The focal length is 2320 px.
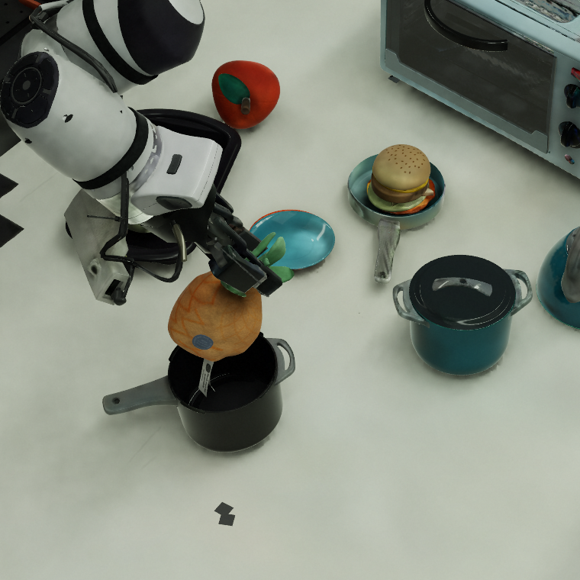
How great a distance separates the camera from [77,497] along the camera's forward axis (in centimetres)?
238.2

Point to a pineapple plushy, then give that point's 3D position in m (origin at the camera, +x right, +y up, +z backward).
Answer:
(224,327), at (-0.065, -0.038, -2.301)

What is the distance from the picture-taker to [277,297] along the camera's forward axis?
2.584 metres

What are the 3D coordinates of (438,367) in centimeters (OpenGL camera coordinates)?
(15.9, -8.3, -248.6)

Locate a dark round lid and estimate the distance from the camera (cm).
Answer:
(459, 278), 246.3 cm

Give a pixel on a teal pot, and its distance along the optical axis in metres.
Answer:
[479, 346], 2.452 metres

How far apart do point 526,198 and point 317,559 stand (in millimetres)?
585

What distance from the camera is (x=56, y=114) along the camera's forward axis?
2038mm

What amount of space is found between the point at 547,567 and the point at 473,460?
0.155 metres

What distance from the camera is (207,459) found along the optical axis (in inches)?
95.12

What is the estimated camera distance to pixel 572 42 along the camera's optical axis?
257.3 centimetres

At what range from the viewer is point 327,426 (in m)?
2.448

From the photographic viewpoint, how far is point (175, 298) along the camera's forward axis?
2584mm

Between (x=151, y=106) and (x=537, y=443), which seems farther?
(x=151, y=106)

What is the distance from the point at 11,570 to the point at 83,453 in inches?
6.53

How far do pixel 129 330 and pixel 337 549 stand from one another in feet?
1.250

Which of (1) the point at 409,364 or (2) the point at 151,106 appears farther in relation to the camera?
(2) the point at 151,106

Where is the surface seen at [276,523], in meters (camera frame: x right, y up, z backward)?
(-0.014, -0.238, -2.355)

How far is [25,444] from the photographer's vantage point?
243.3cm

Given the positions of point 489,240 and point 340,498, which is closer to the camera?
point 340,498

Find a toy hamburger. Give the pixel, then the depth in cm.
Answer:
(407,180), 262.8 cm

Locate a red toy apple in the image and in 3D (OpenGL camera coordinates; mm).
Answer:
(243, 86), at (-55, 240, -2738)
